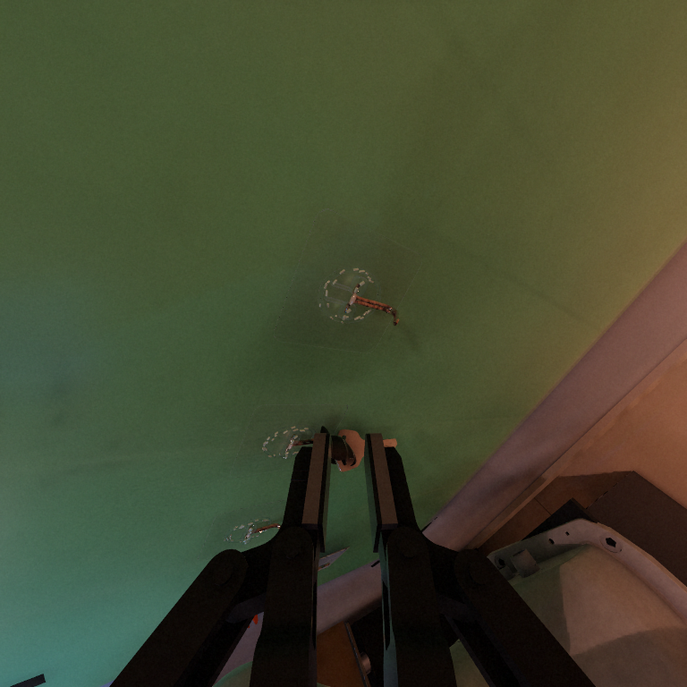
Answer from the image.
please estimate depth for the wall hook at 252,527 18.9 centimetres
What's the depth to the point at 449,90? 9.3 centimetres
Is the point at 46,226 set back farther from the camera than the point at 542,277? Yes or no? No
is the point at 190,72 nearer to camera compared to the point at 194,446
Yes or no? Yes
What's nearer the camera in this picture, the point at 411,15 or the point at 147,501? The point at 411,15
how far is it the wall hook at 252,527 to the point at 449,90 25.7 centimetres
Estimate how far the point at 147,501 lies from the point at 190,72 in the physical scene. 17.4 centimetres
Between the point at 194,446 and the point at 542,277, how far is it? 23.6 centimetres
